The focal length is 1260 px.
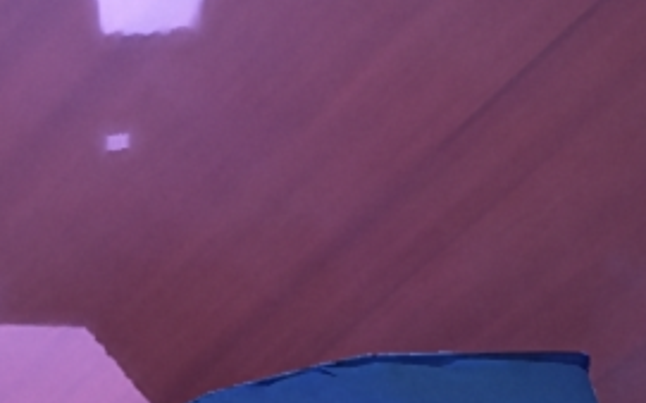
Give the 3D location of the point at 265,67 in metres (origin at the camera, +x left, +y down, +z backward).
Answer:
(0.007, -0.016, -0.152)

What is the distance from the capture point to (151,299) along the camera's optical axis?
16.8 cm

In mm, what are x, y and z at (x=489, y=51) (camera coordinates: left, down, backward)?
(-20, -18, -153)

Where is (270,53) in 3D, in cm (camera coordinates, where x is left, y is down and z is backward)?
(0.6, -1.8, -15.1)

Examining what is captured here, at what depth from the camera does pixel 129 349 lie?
0.173 metres

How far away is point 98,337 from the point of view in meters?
0.171

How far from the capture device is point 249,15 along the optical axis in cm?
14.8

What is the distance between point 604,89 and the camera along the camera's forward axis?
0.157m

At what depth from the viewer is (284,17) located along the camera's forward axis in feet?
0.487

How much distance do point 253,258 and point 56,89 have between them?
0.115 ft

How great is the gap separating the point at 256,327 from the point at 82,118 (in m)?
0.039

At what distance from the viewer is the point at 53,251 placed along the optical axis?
16.3 centimetres

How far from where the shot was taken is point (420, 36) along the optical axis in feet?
0.496

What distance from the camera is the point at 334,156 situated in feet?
0.521
